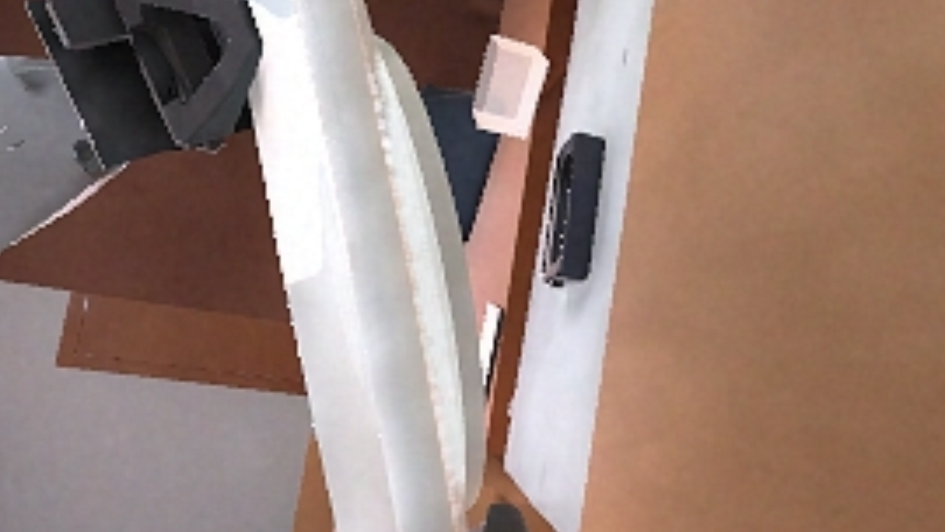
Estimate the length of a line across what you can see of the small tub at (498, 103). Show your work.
Physical span ≈ 12.9 cm
Edge pixels: (498, 132), (521, 42)
Apparent span = sqrt((521 - 498)^2 + (132 - 42)^2) = 93 px
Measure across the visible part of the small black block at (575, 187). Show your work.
Physical span ≈ 11.1 cm
Edge pixels: (563, 286), (582, 133)
Apparent span = sqrt((582 - 563)^2 + (286 - 133)^2) = 154 px
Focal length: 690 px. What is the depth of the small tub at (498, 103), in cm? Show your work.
Depth = focal length * physical span / apparent span = 690 * 12.9 / 93 = 95.7 cm
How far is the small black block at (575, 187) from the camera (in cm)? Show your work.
Depth = focal length * physical span / apparent span = 690 * 11.1 / 154 = 49.7 cm
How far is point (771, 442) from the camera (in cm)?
22.3
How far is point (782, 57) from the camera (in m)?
0.255
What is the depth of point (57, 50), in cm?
26.7
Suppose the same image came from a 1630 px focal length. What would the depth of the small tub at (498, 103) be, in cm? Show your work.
Depth = focal length * physical span / apparent span = 1630 * 12.9 / 93 = 226.1 cm
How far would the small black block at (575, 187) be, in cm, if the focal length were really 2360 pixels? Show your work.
Depth = focal length * physical span / apparent span = 2360 * 11.1 / 154 = 170.1 cm
